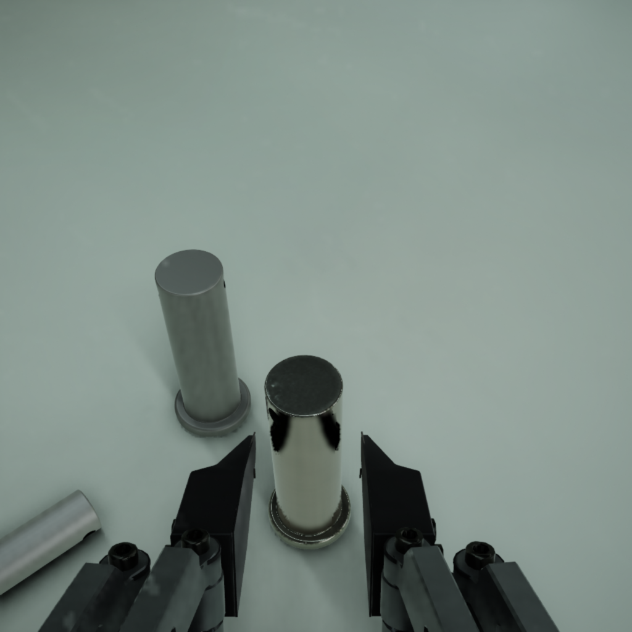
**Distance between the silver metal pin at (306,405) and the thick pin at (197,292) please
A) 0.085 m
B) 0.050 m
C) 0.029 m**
B

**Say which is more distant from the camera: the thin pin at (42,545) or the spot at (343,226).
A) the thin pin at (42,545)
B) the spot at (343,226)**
B

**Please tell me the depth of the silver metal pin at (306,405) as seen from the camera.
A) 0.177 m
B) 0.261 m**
A

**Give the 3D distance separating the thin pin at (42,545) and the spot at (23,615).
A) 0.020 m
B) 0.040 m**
A

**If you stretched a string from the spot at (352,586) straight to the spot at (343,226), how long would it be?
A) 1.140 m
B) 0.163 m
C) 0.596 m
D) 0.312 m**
B

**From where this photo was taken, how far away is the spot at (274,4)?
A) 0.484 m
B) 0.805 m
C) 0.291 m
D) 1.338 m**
A

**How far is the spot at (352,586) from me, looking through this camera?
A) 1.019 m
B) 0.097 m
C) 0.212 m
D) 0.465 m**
C

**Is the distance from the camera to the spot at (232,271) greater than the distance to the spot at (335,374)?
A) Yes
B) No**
A

